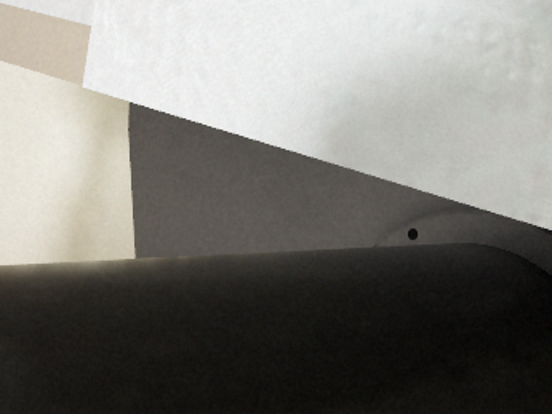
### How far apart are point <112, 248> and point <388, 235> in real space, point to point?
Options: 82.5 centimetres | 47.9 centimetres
82.5 centimetres

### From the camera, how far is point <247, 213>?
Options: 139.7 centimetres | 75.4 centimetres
75.4 centimetres

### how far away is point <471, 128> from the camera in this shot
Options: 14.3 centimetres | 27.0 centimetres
27.0 centimetres

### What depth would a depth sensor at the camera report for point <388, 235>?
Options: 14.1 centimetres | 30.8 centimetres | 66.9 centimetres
66.9 centimetres

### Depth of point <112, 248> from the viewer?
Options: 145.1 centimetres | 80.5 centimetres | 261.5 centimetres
145.1 centimetres

